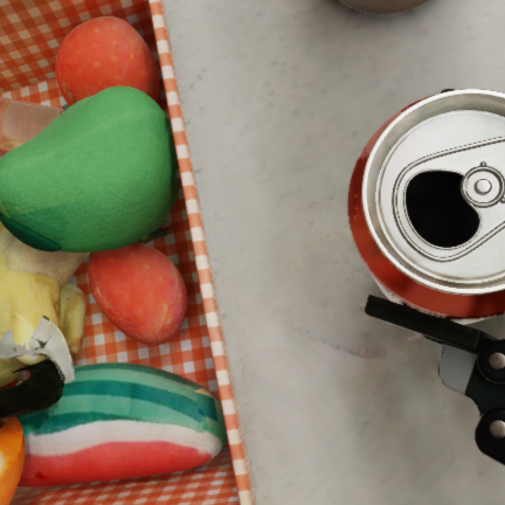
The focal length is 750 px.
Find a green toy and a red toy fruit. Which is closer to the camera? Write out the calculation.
Green toy: pixel (84, 192), depth ~ 29.9 cm
Red toy fruit: pixel (156, 298), depth ~ 34.0 cm
Depths: 29.9 < 34.0
Answer: green toy
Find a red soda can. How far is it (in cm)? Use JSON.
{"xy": [428, 223], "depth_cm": 29.5}
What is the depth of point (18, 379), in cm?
39.1
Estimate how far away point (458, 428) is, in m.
0.338
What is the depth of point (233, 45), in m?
0.386
